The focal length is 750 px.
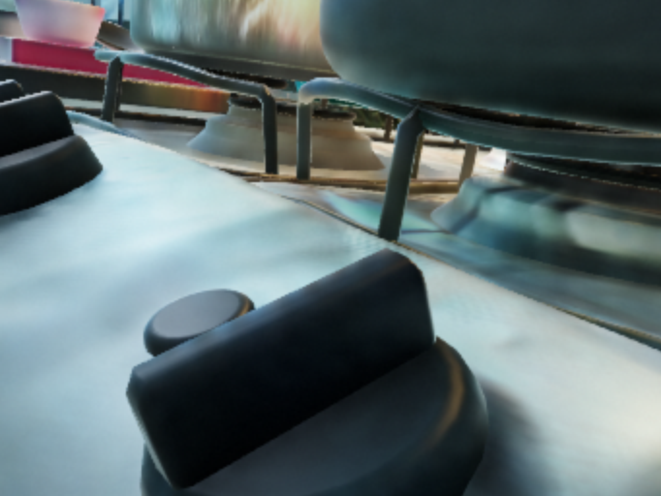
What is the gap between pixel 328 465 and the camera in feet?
0.280

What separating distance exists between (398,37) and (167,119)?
352 mm

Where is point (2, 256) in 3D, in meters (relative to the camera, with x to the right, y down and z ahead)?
(-0.080, 0.003, 0.199)

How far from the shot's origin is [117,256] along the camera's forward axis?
0.179 metres

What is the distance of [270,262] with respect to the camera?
157 millimetres

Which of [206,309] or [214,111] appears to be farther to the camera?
[214,111]

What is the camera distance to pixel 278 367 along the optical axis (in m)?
0.090

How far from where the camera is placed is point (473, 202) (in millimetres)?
220

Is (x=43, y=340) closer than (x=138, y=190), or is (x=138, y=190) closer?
(x=43, y=340)

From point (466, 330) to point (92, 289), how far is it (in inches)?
3.41

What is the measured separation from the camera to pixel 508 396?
3.91 inches

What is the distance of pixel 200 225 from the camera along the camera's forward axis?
186 millimetres

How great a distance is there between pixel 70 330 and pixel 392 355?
0.257 feet

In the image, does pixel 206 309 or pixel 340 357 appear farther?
pixel 206 309

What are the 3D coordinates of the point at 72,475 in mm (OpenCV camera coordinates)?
(-37, 33, 113)

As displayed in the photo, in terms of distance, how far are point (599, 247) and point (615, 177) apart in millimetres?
23

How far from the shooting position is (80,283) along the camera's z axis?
0.170 m

